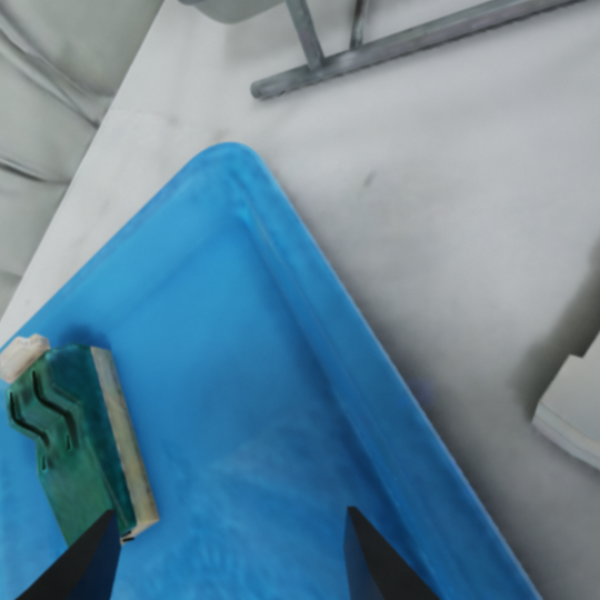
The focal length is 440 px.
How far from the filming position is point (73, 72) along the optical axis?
0.34 meters

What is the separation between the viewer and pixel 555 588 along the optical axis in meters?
0.14

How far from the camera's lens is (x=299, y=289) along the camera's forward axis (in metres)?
0.19

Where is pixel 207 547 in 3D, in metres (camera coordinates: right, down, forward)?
(-0.044, 0.116, 0.197)

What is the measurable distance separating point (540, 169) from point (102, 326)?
250mm

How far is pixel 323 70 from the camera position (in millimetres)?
241

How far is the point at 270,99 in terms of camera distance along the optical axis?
0.27 metres

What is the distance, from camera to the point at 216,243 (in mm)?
251

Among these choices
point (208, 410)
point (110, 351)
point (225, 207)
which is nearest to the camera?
point (208, 410)

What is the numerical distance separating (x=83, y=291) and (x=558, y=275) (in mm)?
247

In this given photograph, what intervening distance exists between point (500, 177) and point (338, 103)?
9.6cm

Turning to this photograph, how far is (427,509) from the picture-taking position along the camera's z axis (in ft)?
0.46

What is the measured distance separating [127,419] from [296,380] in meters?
0.11

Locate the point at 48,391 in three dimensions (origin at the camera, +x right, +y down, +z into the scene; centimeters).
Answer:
(-13.1, 4.7, 21.3)

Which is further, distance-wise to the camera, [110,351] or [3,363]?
[110,351]

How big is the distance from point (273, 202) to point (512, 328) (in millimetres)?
112

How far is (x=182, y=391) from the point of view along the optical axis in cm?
23.1

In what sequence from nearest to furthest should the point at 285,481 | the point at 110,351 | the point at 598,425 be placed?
the point at 598,425, the point at 285,481, the point at 110,351

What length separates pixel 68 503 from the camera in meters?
0.21

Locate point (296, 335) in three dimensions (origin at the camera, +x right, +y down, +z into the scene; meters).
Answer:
(-0.003, 0.017, 0.209)

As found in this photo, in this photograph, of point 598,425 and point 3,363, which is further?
point 3,363

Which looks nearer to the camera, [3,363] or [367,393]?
[367,393]

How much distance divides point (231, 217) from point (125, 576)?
200mm
